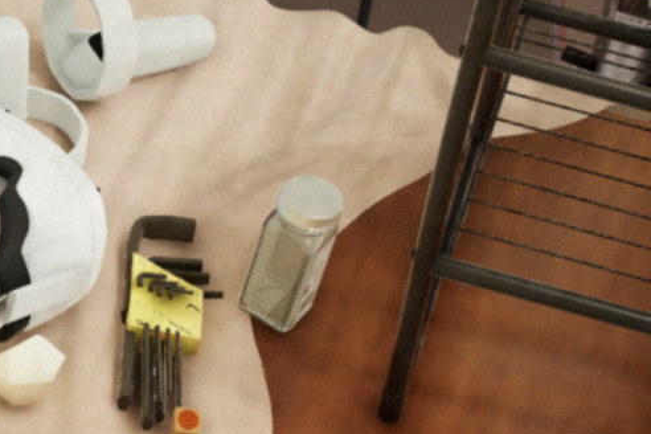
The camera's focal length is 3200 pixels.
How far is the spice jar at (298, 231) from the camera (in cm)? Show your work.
True span: about 11.2 cm
Endpoints: (266, 324), (318, 177)
Apparent span = sqrt((318 - 266)^2 + (324 - 177)^2) = 156 px
Distance = focal length * true span / apparent span = 3200 * 11.2 / 156 = 229.7 cm
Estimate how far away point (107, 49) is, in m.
2.275
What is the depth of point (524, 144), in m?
2.375
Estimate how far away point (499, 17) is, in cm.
226.7
